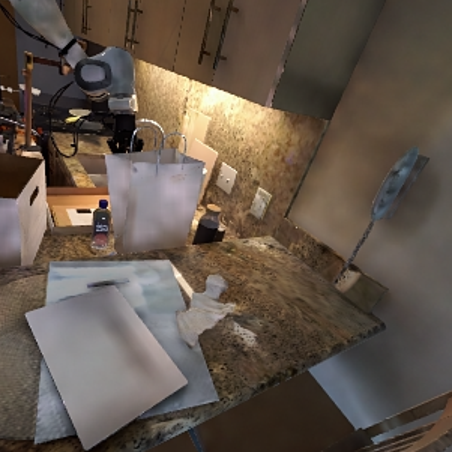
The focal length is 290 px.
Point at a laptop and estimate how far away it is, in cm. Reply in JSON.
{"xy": [93, 341], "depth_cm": 58.2}
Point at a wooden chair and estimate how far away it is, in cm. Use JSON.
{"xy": [292, 418], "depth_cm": 85.5}
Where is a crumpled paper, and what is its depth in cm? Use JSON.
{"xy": [188, 326], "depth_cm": 64.8}
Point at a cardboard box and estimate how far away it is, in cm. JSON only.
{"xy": [0, 212], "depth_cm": 72.3}
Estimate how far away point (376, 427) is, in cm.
79.6
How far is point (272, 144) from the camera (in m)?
1.150
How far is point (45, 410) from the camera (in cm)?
47.0
